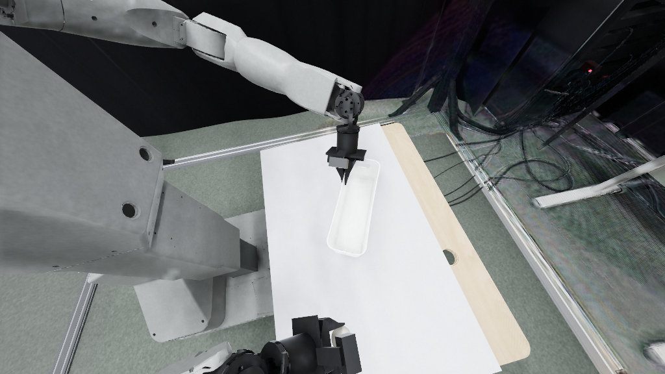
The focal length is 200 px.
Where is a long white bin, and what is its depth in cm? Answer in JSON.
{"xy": [359, 183], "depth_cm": 66.2}
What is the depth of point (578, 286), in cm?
102.5
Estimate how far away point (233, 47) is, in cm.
51.1
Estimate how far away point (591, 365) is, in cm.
88.6
